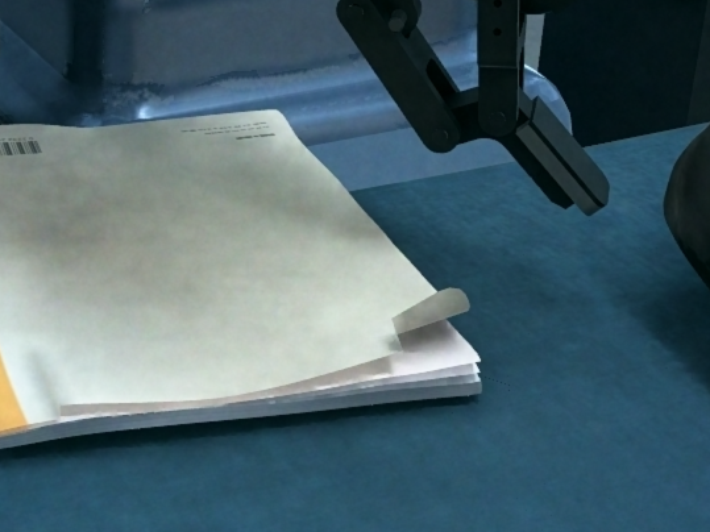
Input: Note to self: check how much farther the spot at [461, 41] is from the camera than the white notebook at [332, 314]. [cm] Roughly is fine. Use a full sentence.
Output: The offset in depth of the spot at [461, 41] relative to the white notebook at [332, 314] is 34 cm.
Input: Note to self: check how much farther the spot at [469, 19] is from the camera than the spot at [358, 256]. [cm] Roughly is fine. Use a full sentence.
Output: The offset in depth of the spot at [469, 19] relative to the spot at [358, 256] is 30 cm.
Input: Say the depth of the spot at [398, 34]. [cm] Roughly is fine. Use a full sentence.
Output: The camera sees the spot at [398, 34] at a depth of 58 cm.
Input: What's the depth to the spot at [399, 24] in cm? Roughly is fine. Use a full sentence.
Output: From the lens, the spot at [399, 24] is about 58 cm away.
Input: What's the distance from my viewpoint to the spot at [52, 374] in cm? Roughly is fine. Use a full sentence.
Output: The depth of the spot at [52, 374] is 54 cm.
Input: Need depth of the spot at [191, 378] from the camera. [cm] Roughly is fine. Use a full sentence.
Output: The spot at [191, 378] has a depth from the camera of 54 cm.
